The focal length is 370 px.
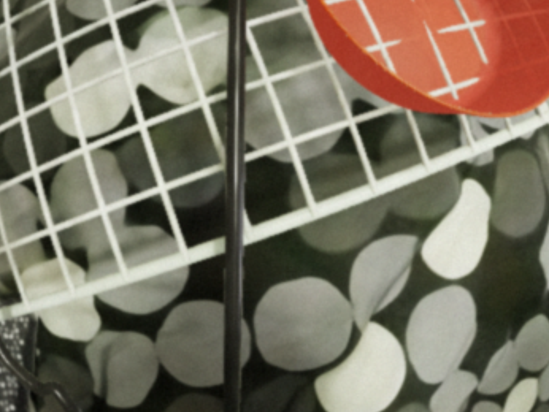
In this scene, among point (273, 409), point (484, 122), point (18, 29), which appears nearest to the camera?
point (273, 409)

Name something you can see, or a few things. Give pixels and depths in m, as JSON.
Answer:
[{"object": "red bowl", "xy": [516, 10], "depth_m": 0.134}, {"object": "white wire shelf rack", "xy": [65, 297], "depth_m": 0.139}]

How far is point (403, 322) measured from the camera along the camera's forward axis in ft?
0.973

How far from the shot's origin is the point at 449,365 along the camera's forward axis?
0.290 m

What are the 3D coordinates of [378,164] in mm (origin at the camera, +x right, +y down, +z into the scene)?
(82, -32, 282)

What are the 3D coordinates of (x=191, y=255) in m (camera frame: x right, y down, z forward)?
(-0.033, 0.020, 0.143)

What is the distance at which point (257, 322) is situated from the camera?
291 mm

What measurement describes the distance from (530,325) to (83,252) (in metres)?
0.416

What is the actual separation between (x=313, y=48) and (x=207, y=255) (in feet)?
0.726

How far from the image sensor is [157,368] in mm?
285

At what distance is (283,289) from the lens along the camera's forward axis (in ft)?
0.924

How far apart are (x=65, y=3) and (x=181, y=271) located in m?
0.303

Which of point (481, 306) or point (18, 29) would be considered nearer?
point (481, 306)

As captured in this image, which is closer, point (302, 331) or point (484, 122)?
point (302, 331)

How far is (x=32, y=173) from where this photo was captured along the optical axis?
13.6cm

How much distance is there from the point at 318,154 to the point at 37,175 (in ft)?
0.664

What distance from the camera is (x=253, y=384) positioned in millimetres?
283

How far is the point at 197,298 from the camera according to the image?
287 millimetres
